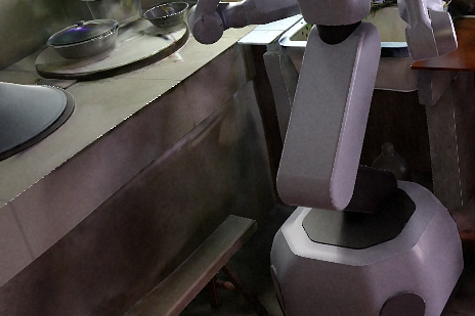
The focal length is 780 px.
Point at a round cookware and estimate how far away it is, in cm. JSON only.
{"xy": [94, 32], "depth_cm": 258.0}
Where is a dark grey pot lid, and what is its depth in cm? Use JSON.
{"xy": [28, 111], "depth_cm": 217.7}
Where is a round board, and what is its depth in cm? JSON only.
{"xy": [141, 39], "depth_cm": 267.7}
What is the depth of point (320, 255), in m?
2.167
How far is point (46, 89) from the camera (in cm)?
236.6
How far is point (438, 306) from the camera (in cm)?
220.1
